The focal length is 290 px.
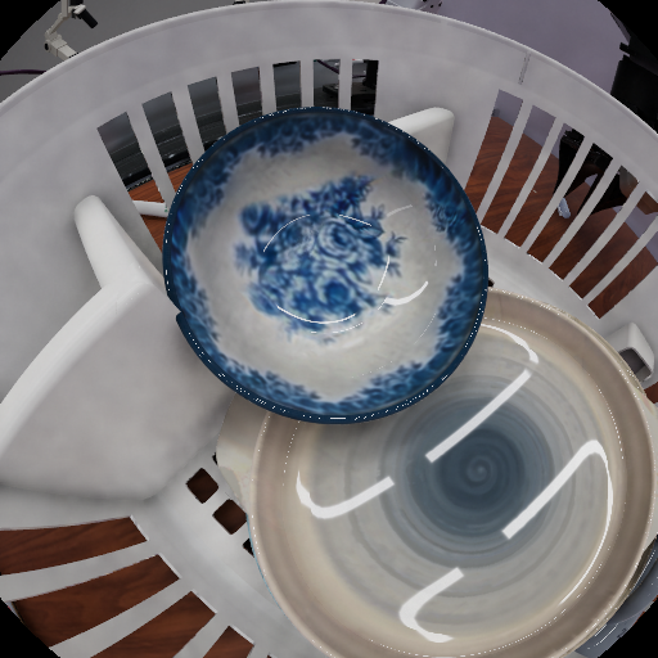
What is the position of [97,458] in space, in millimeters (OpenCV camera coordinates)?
(-84, 47, 75)

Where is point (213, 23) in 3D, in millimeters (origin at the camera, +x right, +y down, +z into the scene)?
(-50, -133, 70)

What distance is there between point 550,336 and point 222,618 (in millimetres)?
212

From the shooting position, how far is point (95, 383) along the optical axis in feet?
0.21

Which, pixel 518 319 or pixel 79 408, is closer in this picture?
pixel 79 408

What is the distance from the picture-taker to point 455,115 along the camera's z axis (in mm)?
132

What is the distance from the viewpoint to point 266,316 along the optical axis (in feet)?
0.38

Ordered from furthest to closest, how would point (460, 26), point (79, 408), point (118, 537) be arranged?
1. point (118, 537)
2. point (460, 26)
3. point (79, 408)

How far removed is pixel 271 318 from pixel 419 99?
15.1 centimetres

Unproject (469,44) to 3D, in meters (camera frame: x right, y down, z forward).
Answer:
(0.078, -0.158, 0.093)

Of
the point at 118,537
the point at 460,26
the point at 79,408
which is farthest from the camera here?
the point at 118,537

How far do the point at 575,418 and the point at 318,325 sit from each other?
0.442 ft

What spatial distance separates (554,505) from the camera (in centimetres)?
8.2

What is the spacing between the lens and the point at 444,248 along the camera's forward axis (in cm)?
12.0

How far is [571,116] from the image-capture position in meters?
0.10

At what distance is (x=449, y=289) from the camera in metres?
0.12

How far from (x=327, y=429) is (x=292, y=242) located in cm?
8.5

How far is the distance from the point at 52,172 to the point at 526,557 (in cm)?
24.1

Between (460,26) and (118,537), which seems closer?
(460,26)

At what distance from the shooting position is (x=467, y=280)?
0.11 meters

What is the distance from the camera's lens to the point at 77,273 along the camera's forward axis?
0.318ft

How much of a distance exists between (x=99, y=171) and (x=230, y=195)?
62 mm

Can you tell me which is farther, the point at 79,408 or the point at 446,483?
the point at 446,483
